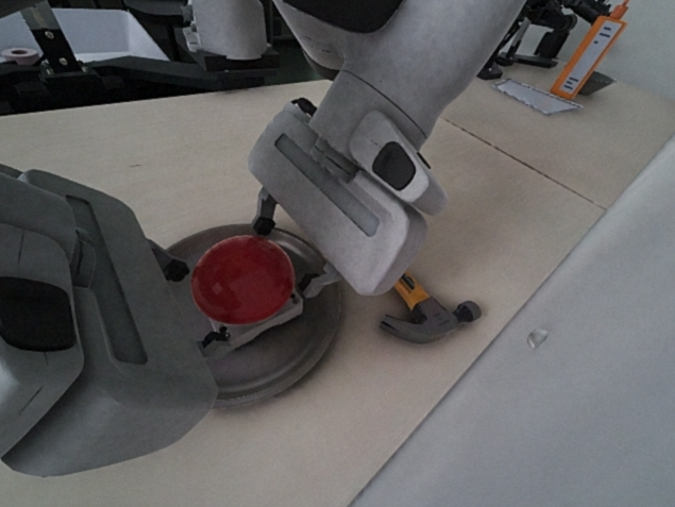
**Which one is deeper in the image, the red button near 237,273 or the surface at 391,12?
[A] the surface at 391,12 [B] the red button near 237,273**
[B]

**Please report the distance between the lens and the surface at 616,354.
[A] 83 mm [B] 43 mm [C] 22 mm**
[A]

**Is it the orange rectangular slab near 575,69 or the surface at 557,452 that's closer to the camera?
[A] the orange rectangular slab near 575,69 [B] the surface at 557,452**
[B]

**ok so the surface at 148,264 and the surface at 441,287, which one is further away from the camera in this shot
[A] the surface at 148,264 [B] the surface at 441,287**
[B]

